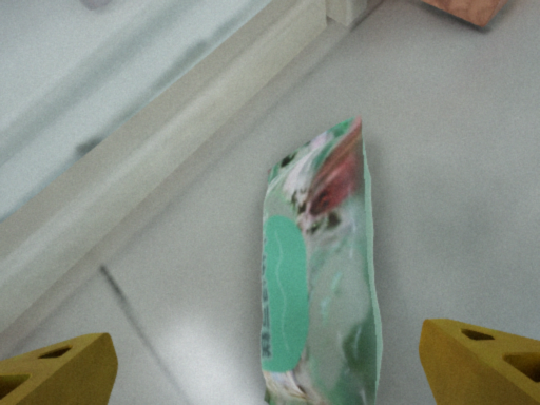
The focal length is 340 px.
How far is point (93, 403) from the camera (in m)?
0.083
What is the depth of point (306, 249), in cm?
16.9
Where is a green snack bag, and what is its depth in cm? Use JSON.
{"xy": [327, 349], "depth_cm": 14.5}
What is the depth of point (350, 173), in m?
0.172
